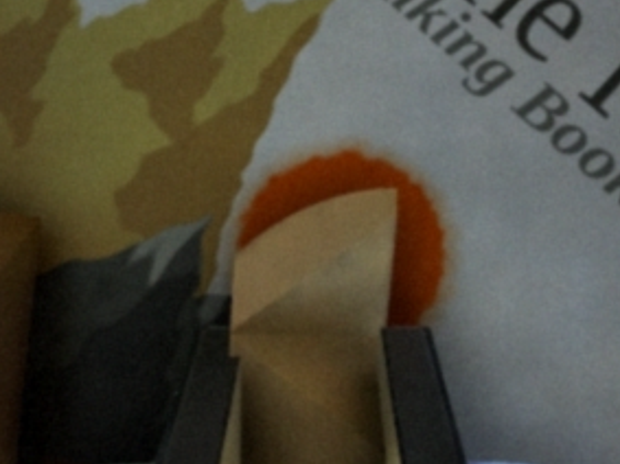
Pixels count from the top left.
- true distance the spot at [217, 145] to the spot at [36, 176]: 1.2 inches
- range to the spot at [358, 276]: 4.4 inches
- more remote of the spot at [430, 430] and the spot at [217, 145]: The spot at [217, 145]
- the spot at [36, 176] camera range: 5.2 inches
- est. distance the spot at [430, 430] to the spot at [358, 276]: 1.1 inches
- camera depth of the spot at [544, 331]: 5.0 inches
